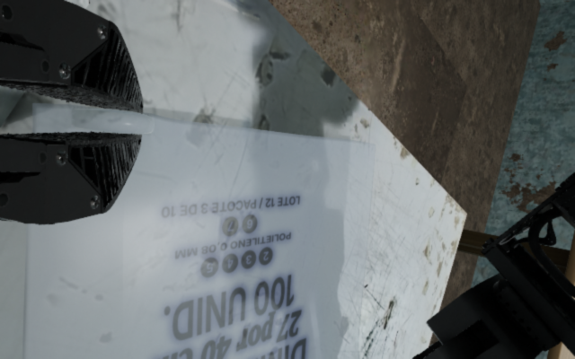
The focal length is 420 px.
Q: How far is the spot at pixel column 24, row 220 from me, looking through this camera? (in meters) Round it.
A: ~0.11 m.
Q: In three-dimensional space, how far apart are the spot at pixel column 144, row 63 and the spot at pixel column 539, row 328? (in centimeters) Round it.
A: ~29 cm.
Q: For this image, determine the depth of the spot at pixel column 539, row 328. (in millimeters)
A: ~262 mm.
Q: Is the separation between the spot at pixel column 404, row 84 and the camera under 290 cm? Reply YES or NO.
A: YES.
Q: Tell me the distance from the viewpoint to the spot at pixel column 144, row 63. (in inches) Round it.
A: ~9 in.
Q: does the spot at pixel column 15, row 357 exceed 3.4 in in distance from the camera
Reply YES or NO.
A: YES.
